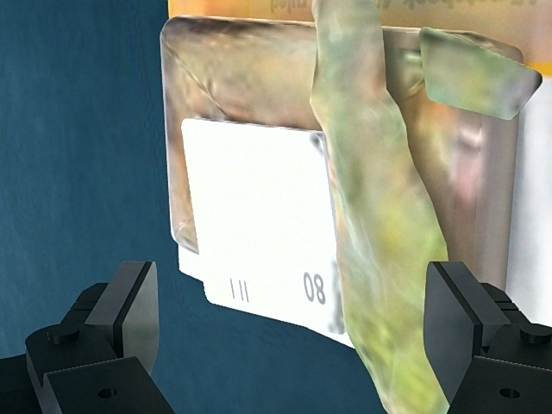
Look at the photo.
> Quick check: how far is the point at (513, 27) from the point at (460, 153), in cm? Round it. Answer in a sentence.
From the point at (513, 27) to the point at (460, 153) it is 4 cm.
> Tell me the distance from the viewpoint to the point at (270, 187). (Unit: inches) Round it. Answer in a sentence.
From the lens, the point at (270, 187) is about 10 in away.
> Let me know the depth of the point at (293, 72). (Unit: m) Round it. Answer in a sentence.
From the lens, the point at (293, 72) is about 0.23 m away.
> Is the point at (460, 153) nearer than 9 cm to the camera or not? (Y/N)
N
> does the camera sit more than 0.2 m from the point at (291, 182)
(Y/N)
Y
